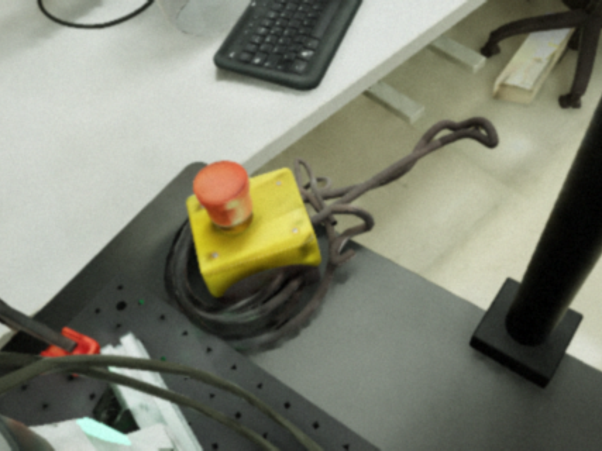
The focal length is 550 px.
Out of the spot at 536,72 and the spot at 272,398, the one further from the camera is the spot at 536,72.
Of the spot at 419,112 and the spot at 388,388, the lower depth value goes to the spot at 388,388.
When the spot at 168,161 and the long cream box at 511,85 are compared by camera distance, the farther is the long cream box at 511,85.
